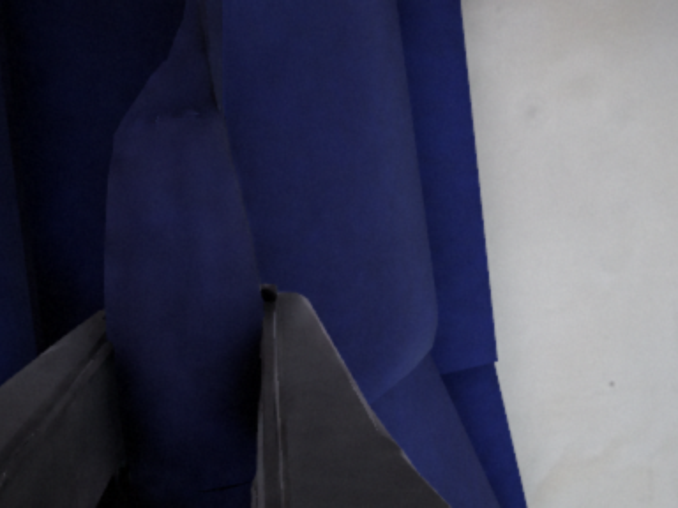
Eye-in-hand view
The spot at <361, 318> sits 13.7cm from the camera.
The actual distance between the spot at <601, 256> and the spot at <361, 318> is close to 7.8cm.
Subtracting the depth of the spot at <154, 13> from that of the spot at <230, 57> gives -3.7cm.
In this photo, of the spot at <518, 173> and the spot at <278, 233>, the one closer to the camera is the spot at <278, 233>.
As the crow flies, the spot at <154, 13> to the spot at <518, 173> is 7.1cm.
